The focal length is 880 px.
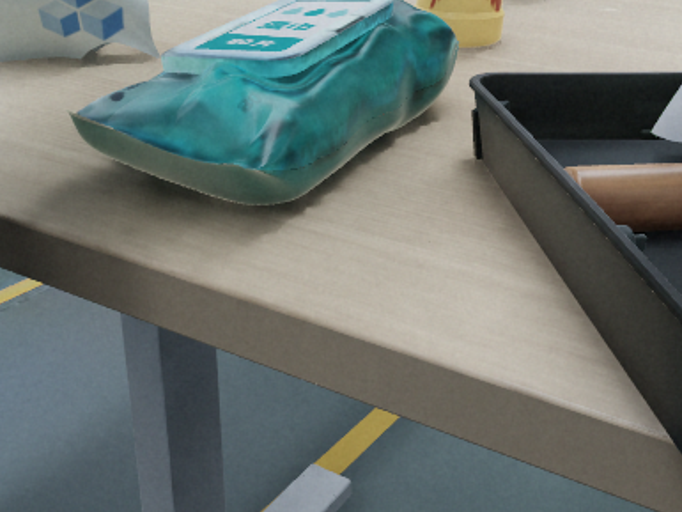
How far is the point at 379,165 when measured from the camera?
1.289 feet

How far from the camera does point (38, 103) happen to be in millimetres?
468

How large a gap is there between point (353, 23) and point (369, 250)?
12.4 cm

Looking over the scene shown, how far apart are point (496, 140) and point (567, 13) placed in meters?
0.406

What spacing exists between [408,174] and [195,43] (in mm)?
109

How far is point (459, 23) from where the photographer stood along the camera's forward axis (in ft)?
1.927

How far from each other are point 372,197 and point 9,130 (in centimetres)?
18.9

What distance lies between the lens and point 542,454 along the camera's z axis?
0.805 ft

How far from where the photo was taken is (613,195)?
0.996ft

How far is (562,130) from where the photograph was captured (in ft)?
1.335

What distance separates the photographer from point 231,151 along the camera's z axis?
325 mm

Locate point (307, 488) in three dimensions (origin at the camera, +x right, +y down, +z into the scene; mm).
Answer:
(-46, 325, 1243)

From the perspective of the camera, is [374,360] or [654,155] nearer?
[374,360]

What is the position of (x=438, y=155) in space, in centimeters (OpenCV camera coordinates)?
(4.6, -4.7, 40.6)

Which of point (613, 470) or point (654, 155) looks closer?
point (613, 470)

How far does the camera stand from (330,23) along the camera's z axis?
0.393 meters

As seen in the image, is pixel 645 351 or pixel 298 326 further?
pixel 298 326
